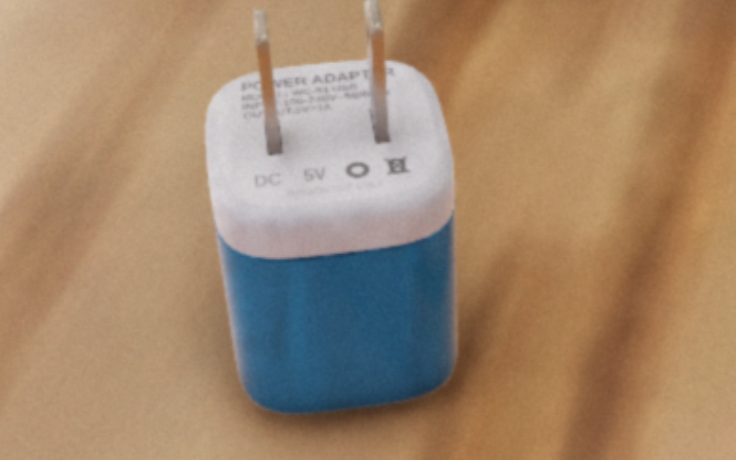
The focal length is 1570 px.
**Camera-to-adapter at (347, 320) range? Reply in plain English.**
The image puts the adapter at (347, 320) at a depth of 189 mm.

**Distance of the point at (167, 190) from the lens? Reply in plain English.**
In camera coordinates, the point at (167, 190) has a depth of 235 mm.

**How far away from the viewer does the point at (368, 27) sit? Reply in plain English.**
Seen from the camera, the point at (368, 27) lies at a depth of 178 mm.

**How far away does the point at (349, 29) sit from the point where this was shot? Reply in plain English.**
The camera is separated from the point at (349, 29) by 262 mm.

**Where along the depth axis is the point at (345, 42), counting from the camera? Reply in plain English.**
The camera sees the point at (345, 42) at a depth of 260 mm.

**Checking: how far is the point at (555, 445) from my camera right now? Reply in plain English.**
The z-distance from the camera to the point at (555, 445) is 196 mm.

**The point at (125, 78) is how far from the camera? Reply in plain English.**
In this image, the depth of the point at (125, 78) is roughly 255 mm.

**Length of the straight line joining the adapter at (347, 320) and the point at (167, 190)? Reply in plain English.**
The direct distance between the adapter at (347, 320) and the point at (167, 190) works out to 56 mm.

